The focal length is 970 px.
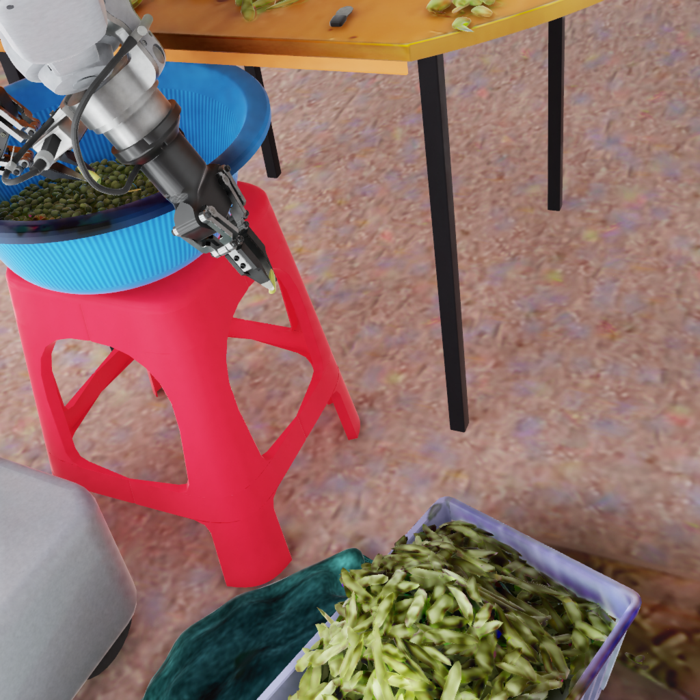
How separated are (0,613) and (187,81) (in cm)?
68.0

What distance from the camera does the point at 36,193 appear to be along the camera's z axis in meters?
1.231

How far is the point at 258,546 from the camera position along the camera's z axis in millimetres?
1315

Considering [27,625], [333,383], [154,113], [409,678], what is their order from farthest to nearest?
[333,383]
[27,625]
[409,678]
[154,113]

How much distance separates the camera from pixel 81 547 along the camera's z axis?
44.52 inches

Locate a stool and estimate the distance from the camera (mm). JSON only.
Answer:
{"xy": [224, 489], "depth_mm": 1254}

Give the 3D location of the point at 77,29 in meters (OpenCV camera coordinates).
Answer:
(-0.191, -0.224, 0.678)

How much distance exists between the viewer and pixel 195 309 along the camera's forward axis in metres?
1.132

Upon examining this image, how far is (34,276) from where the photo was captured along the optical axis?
1.091m

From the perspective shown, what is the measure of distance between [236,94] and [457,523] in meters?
0.583

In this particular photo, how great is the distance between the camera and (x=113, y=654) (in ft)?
4.150

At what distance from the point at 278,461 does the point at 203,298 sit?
0.941ft

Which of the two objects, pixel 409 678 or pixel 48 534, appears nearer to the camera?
pixel 409 678

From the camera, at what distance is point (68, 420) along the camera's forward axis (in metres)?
1.441

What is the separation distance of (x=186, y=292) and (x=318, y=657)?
17.03 inches

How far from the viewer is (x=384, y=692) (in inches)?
37.49

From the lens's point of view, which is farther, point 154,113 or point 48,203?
point 48,203

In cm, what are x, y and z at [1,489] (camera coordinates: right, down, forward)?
(-42.7, 17.1, 118.6)
